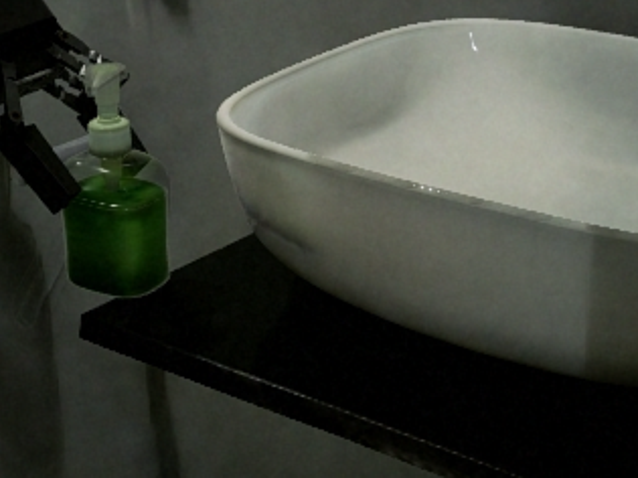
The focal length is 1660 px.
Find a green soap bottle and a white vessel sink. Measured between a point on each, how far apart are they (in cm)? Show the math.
Green soap bottle: at (114, 244), depth: about 105.3 cm
White vessel sink: at (535, 132), depth: about 126.3 cm
Offset across the image: about 29.3 cm
Depth offset = 126.3 - 105.3 = 21.0 cm
Straight-line distance = sqrt(offset across the image^2 + depth offset^2) = sqrt(29.3^2 + 21.0^2) = 36.0 cm
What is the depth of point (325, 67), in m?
1.21
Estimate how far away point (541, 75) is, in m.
1.28
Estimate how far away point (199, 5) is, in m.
1.61
